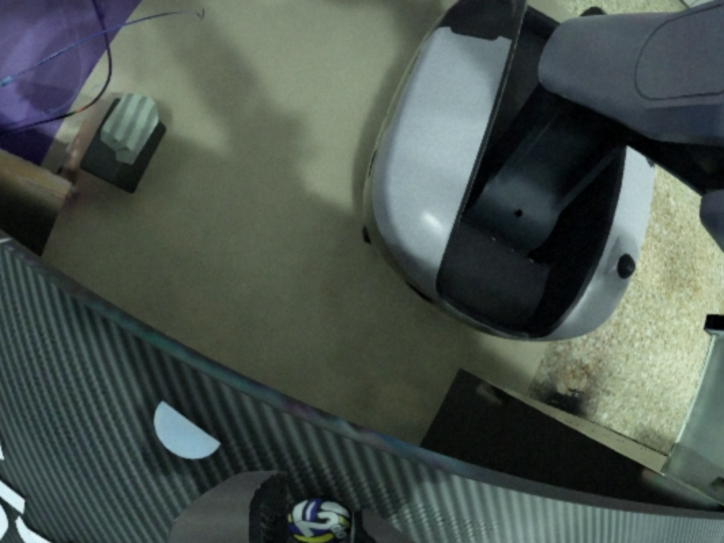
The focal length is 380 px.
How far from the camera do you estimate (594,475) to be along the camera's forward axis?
0.396 meters

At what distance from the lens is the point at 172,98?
86.3cm

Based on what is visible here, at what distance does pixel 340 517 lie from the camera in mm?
104

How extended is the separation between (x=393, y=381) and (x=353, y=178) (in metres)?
0.512

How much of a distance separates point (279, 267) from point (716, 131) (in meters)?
0.852

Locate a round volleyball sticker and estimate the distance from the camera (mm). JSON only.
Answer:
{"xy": [310, 520], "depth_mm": 102}

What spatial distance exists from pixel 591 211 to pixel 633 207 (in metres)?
0.100

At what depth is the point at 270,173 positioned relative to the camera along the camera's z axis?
89.6 centimetres

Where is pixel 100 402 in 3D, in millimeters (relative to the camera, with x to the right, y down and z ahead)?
(-82, 44, 97)

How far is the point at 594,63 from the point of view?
361mm

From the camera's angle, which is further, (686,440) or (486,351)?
(486,351)

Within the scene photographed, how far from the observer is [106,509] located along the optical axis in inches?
3.74

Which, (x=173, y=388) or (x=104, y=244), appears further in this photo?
(x=104, y=244)

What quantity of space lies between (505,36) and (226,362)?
946mm

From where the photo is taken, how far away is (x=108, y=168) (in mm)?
717

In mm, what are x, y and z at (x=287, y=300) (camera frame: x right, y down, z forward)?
(-176, 69, 894)

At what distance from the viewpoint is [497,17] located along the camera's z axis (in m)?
0.599

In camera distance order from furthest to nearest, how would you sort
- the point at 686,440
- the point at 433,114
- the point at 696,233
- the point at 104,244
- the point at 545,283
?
1. the point at 696,233
2. the point at 104,244
3. the point at 545,283
4. the point at 433,114
5. the point at 686,440
